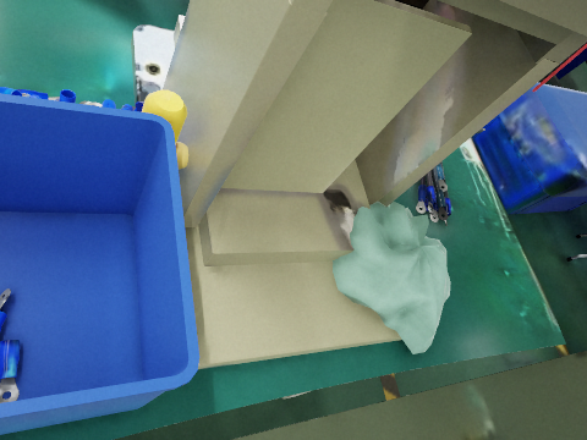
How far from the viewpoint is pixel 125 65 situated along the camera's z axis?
49.0 centimetres

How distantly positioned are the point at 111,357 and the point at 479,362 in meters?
1.522

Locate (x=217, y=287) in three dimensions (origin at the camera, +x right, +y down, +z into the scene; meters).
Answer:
(-0.068, 0.061, 0.397)

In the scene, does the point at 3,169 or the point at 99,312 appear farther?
the point at 99,312

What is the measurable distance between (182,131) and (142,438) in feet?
2.903

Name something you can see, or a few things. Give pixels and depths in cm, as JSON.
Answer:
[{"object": "loose blue connector", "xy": [12, 350], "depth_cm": 31.2}, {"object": "pale green rag", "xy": [380, 232], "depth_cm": 46.6}]

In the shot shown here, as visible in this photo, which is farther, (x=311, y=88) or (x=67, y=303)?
(x=67, y=303)

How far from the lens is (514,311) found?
0.578 m

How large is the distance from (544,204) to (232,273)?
2.105 metres

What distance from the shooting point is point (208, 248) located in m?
0.390

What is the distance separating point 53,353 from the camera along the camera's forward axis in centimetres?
33.1

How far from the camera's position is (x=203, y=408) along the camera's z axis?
0.360 metres

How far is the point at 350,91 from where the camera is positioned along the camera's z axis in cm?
32.6

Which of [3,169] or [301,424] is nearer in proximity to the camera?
[3,169]

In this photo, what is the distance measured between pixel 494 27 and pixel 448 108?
0.078m

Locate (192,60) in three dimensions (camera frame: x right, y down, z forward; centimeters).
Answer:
(-8.5, -13.5, 37.3)

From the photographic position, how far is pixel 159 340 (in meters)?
0.302

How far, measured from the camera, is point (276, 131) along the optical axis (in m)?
0.352
